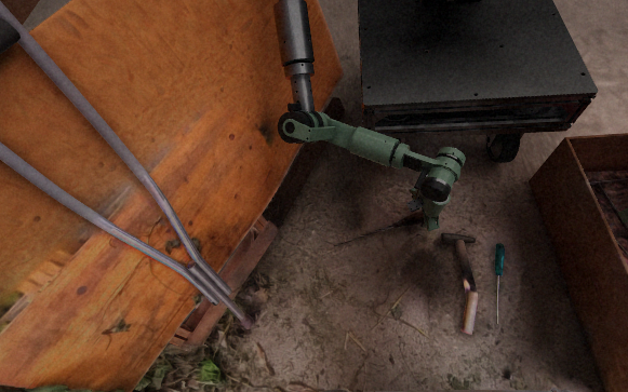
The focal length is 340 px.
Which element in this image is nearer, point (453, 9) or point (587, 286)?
point (587, 286)

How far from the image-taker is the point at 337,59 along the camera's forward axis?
1.133 meters

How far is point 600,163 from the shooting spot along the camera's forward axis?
38.16 inches

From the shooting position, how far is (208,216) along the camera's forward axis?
2.639ft

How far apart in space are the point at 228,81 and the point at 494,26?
71.8 cm

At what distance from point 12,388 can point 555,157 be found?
1304 mm

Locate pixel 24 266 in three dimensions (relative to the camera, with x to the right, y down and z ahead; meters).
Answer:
(-0.459, 0.111, 0.547)

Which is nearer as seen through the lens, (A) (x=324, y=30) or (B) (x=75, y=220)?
(B) (x=75, y=220)

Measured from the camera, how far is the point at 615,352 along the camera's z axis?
2.474 ft

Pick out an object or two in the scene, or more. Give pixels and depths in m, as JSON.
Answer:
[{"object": "brown wooden box", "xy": [564, 191], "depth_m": 0.896}, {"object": "hammer", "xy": [468, 308], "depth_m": 0.883}, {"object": "long screwdriver", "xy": [416, 219], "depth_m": 1.023}]

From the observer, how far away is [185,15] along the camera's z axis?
0.646 meters

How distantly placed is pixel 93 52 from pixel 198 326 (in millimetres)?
686

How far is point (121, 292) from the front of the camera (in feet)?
2.249

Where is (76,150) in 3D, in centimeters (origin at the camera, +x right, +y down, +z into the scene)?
(-38.6, -7.4, 55.8)

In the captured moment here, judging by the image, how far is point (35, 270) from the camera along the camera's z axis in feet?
1.838

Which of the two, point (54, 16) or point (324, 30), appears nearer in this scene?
point (54, 16)

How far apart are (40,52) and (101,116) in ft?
0.398

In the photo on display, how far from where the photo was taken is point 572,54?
82.6cm
